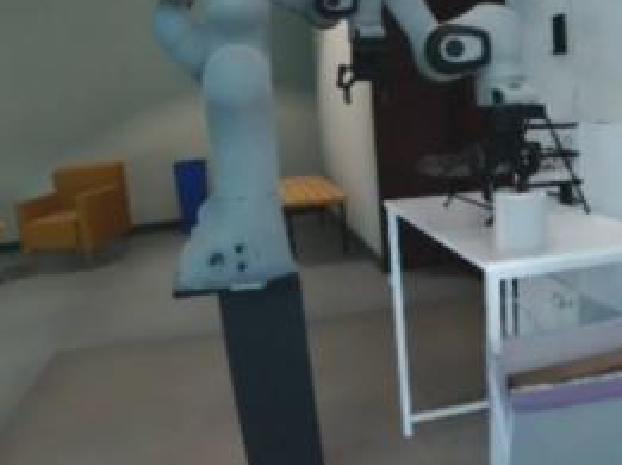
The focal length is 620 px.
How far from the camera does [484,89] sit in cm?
99.3

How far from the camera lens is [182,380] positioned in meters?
2.550

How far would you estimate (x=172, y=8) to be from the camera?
4.686ft

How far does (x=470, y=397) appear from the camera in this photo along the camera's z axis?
6.933ft

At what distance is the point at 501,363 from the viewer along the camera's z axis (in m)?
1.054

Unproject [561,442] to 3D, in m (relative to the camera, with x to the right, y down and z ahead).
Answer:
(0.430, 0.370, 0.985)

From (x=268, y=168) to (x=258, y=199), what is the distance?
0.053 meters

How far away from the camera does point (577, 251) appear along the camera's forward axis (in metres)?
1.023

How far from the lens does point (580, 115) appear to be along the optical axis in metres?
1.377

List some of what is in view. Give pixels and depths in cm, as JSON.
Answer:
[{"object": "hanging pouch", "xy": [523, 451], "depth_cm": 99.0}, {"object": "toilet paper roll", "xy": [523, 218], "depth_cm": 102.5}]

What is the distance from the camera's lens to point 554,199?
5.133 ft

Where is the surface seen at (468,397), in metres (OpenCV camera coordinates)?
(0.552, 0.589, 2.116)
